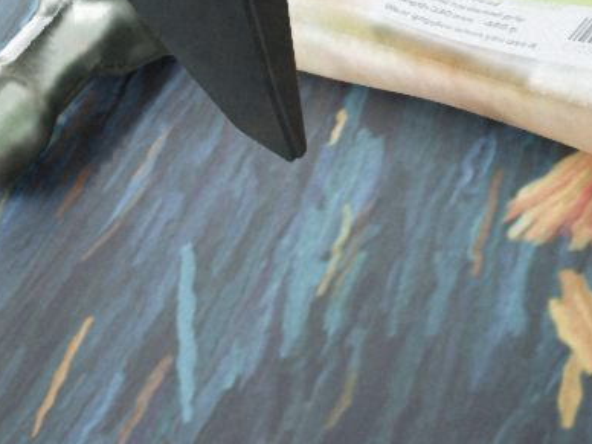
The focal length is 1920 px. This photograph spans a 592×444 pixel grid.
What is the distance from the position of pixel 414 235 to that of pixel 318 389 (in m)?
0.036

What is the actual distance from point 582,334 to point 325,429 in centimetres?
4.7

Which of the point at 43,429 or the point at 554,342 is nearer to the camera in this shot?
the point at 554,342

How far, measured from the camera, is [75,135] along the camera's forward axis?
17.02 inches

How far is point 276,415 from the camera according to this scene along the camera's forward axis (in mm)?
337

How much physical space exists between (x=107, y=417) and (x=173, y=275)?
3.5cm

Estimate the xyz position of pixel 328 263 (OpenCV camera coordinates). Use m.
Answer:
(0.006, 0.008, 0.358)

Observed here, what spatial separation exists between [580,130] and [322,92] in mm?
81

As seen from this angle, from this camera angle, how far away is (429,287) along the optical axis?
341mm

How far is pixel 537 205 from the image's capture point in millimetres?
342

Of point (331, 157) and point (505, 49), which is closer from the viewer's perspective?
point (505, 49)

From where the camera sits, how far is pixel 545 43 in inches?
13.32

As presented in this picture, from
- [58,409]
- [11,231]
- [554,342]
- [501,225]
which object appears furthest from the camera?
[11,231]

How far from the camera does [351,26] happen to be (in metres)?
0.373

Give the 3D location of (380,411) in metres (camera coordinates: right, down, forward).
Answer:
(0.014, 0.032, 0.325)

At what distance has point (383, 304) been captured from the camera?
1.126ft

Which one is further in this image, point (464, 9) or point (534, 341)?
point (464, 9)

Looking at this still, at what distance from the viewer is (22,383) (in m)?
0.378

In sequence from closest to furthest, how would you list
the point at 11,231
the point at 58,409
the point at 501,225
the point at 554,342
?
1. the point at 554,342
2. the point at 501,225
3. the point at 58,409
4. the point at 11,231

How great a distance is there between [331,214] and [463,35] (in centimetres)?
4.3

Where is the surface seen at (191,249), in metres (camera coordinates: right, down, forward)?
(-0.021, 0.005, 0.382)

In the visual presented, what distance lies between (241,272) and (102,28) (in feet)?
0.281

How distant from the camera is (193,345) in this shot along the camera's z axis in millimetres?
361
